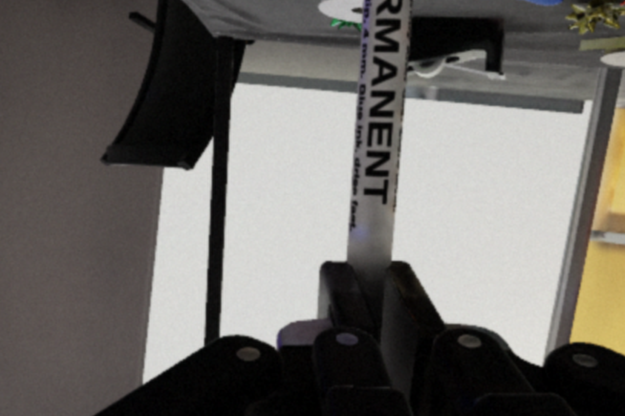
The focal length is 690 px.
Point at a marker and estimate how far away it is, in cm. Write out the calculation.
Position in the image: (390, 33)
Opposite edges: (353, 157), (398, 160)
Apparent size = sqrt((398 - 353)^2 + (160 - 157)^2) = 45 px
Actual size ≈ 1.0 cm
Distance from the camera = focal length * actual size / apparent size = 690 * 1.0 / 45 = 15.3 cm
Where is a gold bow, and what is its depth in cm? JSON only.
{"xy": [596, 13], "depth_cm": 72.4}
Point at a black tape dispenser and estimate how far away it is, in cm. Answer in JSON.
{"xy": [427, 40], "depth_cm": 86.6}
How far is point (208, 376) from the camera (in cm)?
11.2
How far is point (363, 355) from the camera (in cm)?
11.9
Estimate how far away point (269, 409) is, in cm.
11.8
